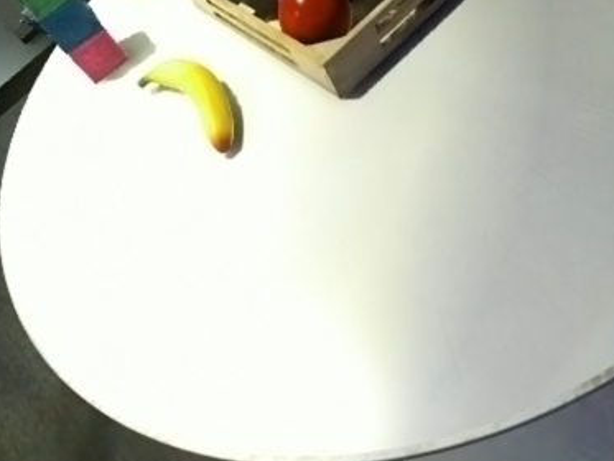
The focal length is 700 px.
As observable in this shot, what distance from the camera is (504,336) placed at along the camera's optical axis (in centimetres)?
51.9

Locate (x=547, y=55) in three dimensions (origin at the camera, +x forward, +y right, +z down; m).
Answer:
(0.643, 0.227, -0.165)

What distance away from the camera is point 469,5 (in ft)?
2.35

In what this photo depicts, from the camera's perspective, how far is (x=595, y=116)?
23.14 inches

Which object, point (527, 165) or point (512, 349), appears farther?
point (527, 165)

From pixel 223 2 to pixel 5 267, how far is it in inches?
14.76

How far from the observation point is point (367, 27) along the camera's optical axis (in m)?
0.69

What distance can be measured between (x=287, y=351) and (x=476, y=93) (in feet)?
0.98

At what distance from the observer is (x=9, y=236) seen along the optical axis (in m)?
0.81

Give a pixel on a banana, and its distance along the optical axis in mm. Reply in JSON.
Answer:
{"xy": [200, 91], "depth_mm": 754}

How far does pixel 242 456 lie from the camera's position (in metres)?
0.55

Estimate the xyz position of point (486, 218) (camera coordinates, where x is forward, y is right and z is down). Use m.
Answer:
(0.578, 0.151, -0.011)

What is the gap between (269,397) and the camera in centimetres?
57.2

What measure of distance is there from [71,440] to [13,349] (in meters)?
0.42

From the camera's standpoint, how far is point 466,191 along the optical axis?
23.61 inches

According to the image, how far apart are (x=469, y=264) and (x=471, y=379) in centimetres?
9.7

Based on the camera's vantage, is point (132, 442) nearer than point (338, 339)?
No

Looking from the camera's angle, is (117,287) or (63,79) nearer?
(117,287)
